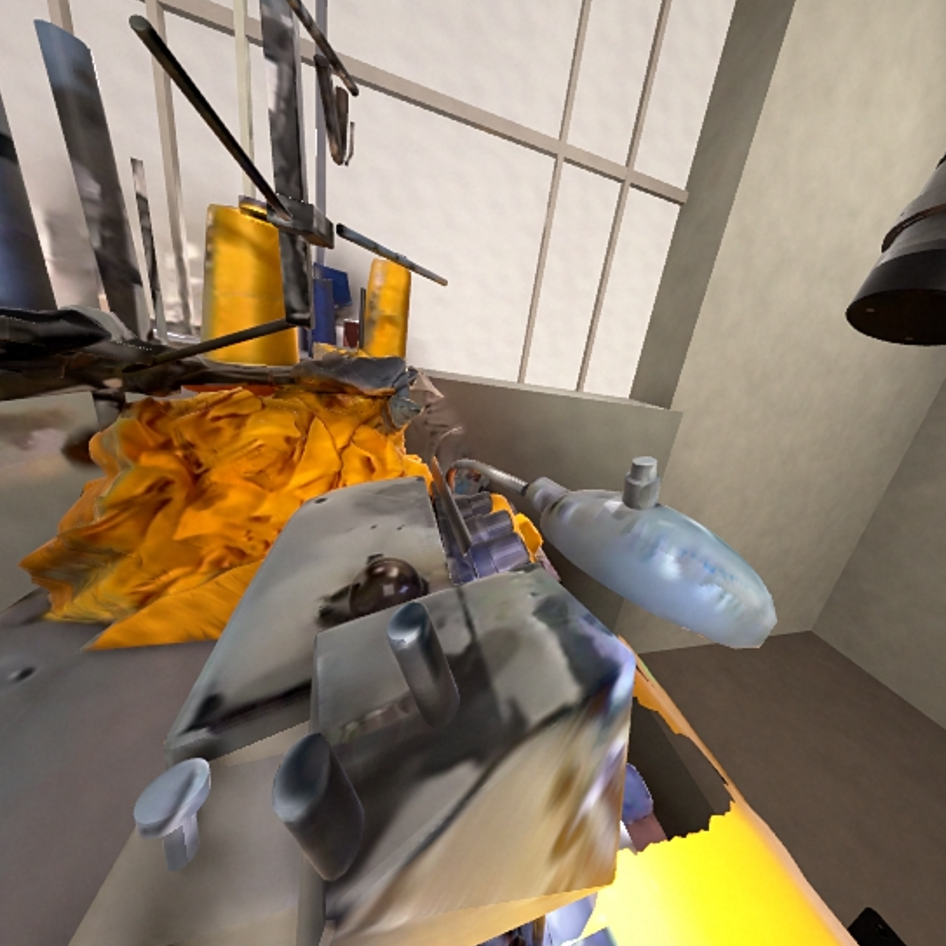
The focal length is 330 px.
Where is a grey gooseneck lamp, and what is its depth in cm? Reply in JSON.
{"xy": [669, 561], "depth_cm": 8.6}
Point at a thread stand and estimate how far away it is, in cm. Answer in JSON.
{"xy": [13, 354], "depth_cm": 20.9}
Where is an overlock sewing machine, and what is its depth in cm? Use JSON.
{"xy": [441, 784], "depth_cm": 6.1}
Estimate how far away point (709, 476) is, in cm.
107.1
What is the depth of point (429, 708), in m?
0.067
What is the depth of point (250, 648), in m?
0.116
